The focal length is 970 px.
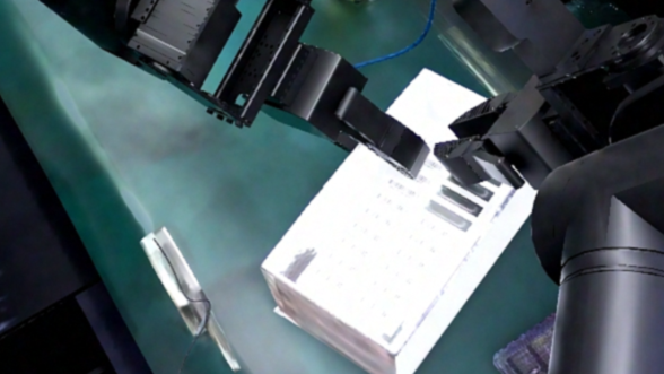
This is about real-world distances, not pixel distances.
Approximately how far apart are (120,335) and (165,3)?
57.6 centimetres

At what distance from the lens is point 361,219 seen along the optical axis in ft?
2.573

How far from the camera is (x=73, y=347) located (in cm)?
126.3

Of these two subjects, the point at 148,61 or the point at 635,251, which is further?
the point at 148,61

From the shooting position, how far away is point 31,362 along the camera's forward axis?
1.224 metres

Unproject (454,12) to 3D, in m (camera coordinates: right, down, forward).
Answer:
(0.121, -0.172, 0.959)

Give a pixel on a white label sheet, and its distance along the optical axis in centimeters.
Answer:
(399, 259), 76.2 centimeters

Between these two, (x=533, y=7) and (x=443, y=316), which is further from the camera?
(x=443, y=316)

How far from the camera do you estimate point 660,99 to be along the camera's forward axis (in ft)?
1.705

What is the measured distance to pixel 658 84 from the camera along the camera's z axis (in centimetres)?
51.4

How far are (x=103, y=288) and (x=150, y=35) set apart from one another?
58.2 cm

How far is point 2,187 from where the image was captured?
1240mm

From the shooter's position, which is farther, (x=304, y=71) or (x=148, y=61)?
(x=304, y=71)

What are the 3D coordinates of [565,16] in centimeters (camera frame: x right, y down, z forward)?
(14.1, -10.3, 58.7)

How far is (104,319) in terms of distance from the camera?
1132mm

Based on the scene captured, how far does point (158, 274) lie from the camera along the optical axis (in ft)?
2.751

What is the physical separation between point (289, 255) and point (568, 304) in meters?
0.321

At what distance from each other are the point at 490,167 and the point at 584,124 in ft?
0.291
